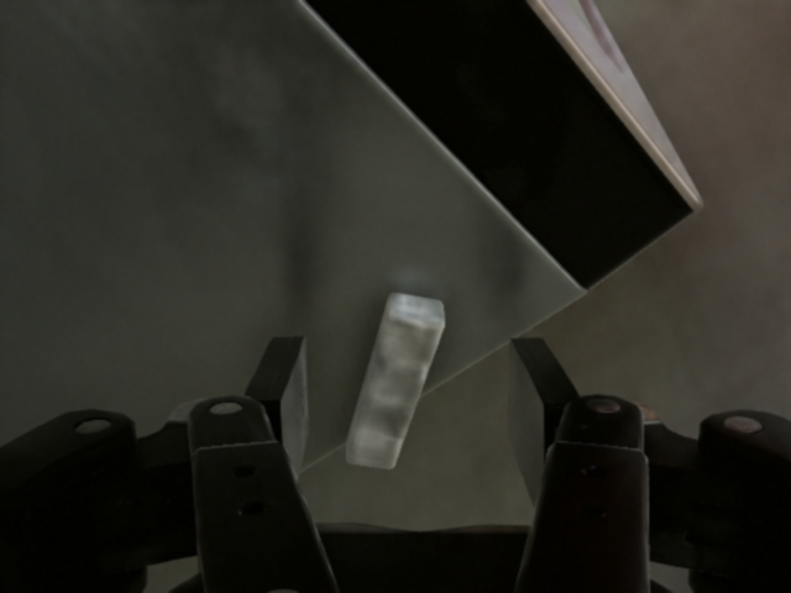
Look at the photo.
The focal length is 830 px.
Relative to the gripper's current aim, how far over and up or down is the spot at pixel x=480, y=282?
=> Right by 1.5 centimetres and up by 1.9 centimetres.
Relative to the gripper's current aim, how far over and up or down is the spot at pixel x=6, y=353?
=> Left by 8.8 centimetres and up by 0.1 centimetres.
Relative to the gripper's current aim, how far over and up or down is the spot at pixel x=90, y=313?
=> Left by 6.7 centimetres and up by 1.2 centimetres.
Estimate the straight-line distance from the gripper tips to the small block.
=> Approx. 0.5 centimetres.
How far ahead of the fingertips is the spot at pixel x=90, y=313, measured along the gripper's pointing direction?
=> Approx. 0.8 centimetres.
